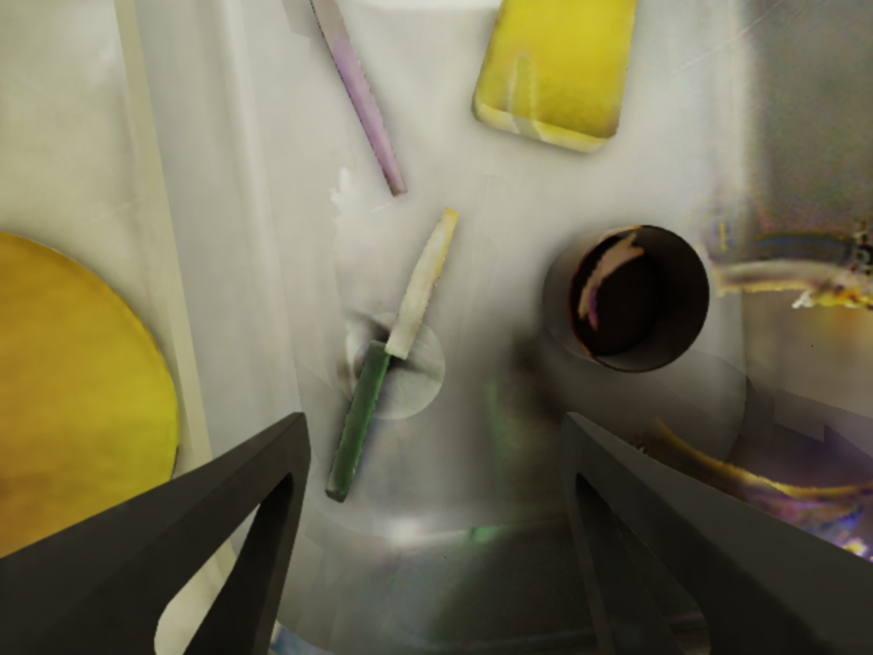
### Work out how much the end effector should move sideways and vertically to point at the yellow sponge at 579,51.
The lateral and vertical move bringing the gripper in line with the yellow sponge is 76 mm to the right and 93 mm up.

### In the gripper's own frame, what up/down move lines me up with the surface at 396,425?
The TCP, moving up or down in the tool frame to center on the surface at 396,425, needs to go 110 mm down.

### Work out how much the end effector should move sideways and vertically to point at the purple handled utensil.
The lateral and vertical move bringing the gripper in line with the purple handled utensil is 48 mm to the left and 89 mm up.

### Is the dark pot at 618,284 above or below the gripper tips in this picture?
In the picture, the dark pot at 618,284 is above the gripper tips.

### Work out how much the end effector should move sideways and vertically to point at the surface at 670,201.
The lateral and vertical move bringing the gripper in line with the surface at 670,201 is 141 mm to the right and 14 mm up.

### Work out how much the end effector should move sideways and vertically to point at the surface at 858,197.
The lateral and vertical move bringing the gripper in line with the surface at 858,197 is 184 mm to the right and 33 mm up.

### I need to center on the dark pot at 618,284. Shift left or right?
The side of the gripper that the dark pot is on is the right.

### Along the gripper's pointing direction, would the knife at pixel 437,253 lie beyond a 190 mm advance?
no

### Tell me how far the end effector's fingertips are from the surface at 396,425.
The gap between the jaw tips and the surface at 396,425 is about 182 mm.

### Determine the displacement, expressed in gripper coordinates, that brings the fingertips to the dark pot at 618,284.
Measured from the fingertips in the end effector's frame, the dark pot at 618,284 lies 110 mm to the right, 30 mm down and 173 mm forward.

